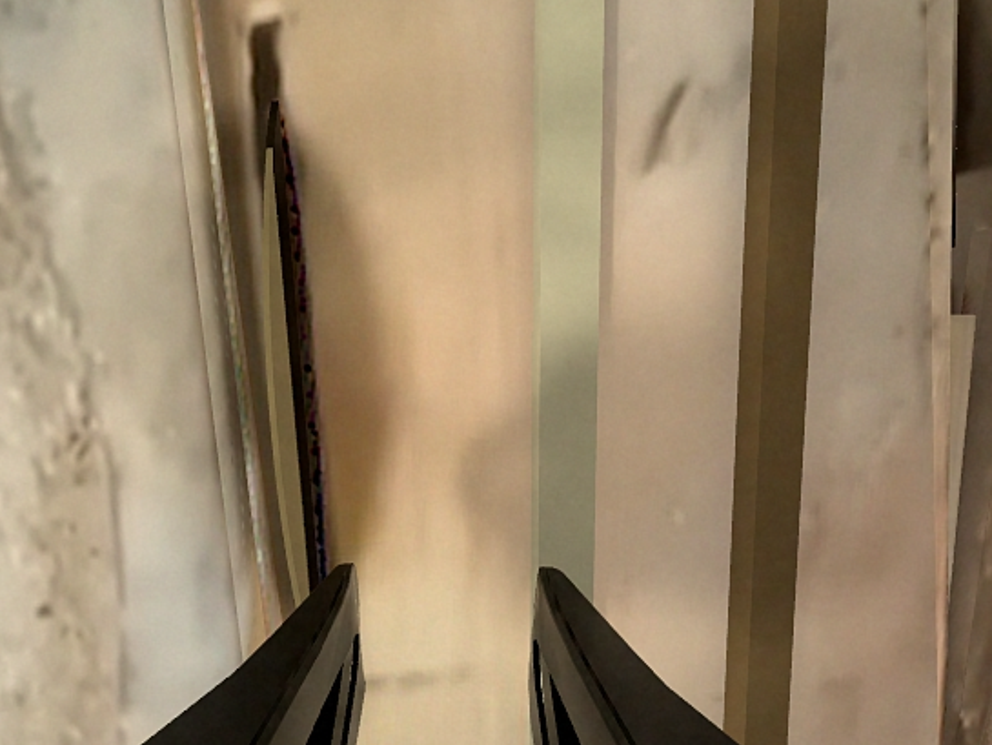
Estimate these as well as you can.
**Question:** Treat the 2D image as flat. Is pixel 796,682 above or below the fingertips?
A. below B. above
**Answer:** A

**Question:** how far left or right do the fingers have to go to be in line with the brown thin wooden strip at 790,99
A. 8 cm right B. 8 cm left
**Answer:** A

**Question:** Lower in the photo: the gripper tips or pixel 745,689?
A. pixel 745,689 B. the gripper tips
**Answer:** A

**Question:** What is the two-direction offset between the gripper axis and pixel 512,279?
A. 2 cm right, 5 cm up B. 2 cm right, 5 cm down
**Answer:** A

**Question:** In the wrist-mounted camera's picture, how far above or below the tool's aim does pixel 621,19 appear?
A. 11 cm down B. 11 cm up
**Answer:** B

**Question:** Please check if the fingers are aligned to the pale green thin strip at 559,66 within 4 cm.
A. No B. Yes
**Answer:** A

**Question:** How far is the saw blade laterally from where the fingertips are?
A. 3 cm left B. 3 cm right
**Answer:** A

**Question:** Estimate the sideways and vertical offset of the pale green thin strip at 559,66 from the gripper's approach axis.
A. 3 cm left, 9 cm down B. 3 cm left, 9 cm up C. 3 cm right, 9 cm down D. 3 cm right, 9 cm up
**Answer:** D

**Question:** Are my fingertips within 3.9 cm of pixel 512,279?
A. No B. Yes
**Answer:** A

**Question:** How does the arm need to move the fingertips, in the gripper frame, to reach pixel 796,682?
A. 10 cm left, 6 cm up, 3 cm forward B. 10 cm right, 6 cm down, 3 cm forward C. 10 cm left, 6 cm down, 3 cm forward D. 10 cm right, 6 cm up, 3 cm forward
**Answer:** B

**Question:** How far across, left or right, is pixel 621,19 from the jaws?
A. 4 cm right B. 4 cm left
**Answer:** A

